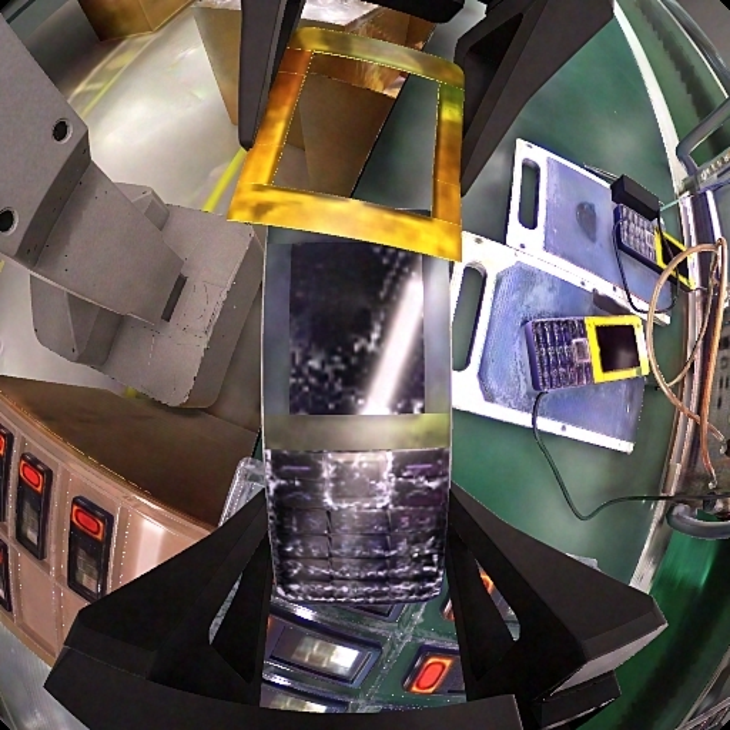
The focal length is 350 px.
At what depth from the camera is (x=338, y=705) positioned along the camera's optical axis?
20.5 cm

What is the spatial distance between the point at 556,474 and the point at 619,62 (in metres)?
0.758

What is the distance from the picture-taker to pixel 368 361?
0.319 ft

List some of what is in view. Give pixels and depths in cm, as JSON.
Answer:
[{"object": "brown cardboard box", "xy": [144, 445], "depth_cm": 41.0}]

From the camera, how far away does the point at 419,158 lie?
0.288 metres

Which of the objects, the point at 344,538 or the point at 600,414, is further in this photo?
the point at 600,414

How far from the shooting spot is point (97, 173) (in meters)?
0.362

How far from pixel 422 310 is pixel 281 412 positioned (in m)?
0.049

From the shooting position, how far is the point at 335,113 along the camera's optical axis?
0.622m

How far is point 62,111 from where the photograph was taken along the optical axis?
0.689 ft

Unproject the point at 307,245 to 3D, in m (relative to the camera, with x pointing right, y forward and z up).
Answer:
(-0.017, 0.097, 0.035)

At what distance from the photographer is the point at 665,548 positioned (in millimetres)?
252

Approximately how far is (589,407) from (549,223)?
168 mm

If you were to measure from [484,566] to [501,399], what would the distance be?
0.198 m

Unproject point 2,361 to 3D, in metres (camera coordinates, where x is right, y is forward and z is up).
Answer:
(-1.595, 0.947, 0.016)

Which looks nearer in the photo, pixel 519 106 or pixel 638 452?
pixel 519 106

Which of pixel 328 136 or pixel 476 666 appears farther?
pixel 328 136

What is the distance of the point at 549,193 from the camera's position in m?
0.278
